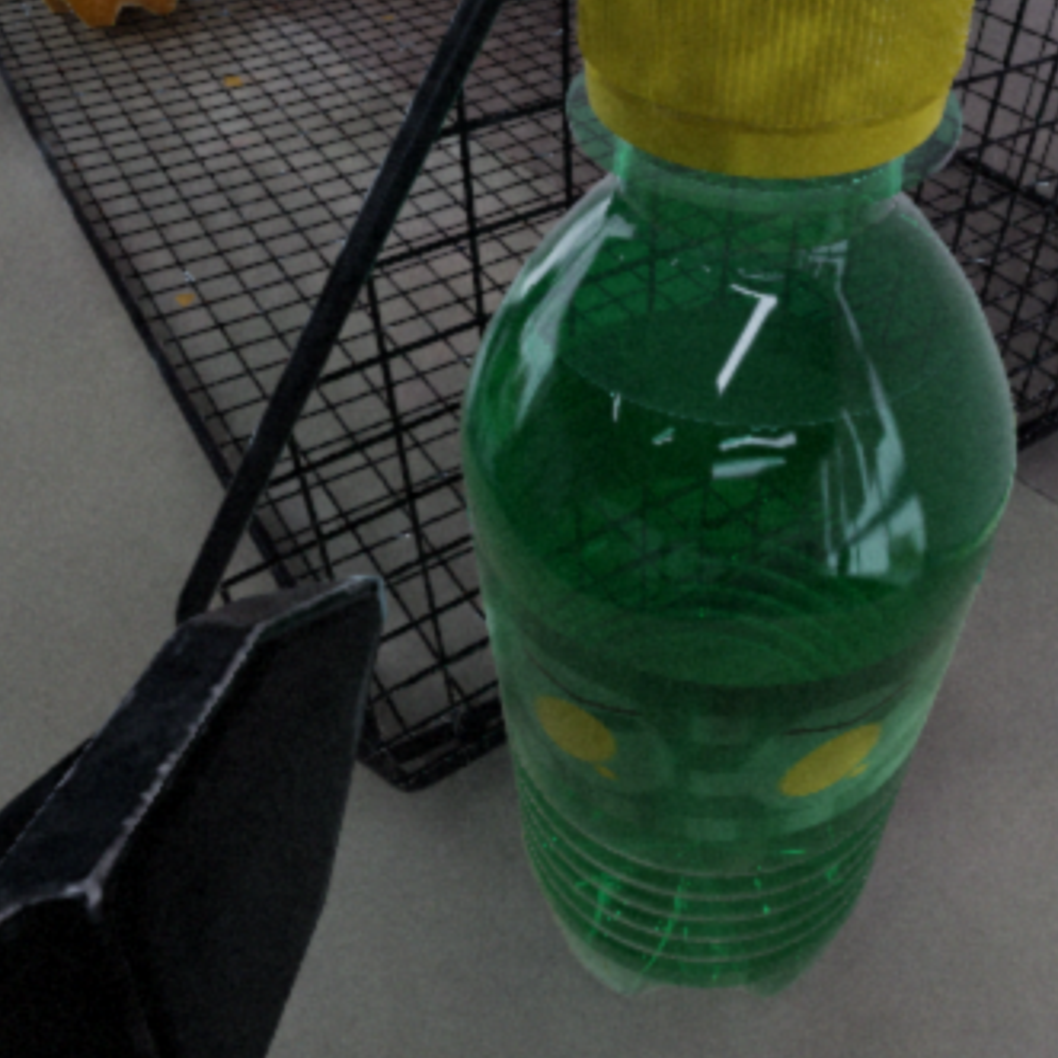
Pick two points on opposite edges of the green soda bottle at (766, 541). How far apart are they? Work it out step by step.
Physical size: about 4.9 cm
Edge pixels: (470, 524), (990, 555)
Size in the image = sqrt((990 - 470)^2 + (555 - 524)^2) = 521 px
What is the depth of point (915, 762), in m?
0.199
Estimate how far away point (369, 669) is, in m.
0.101
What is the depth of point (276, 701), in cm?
7.7
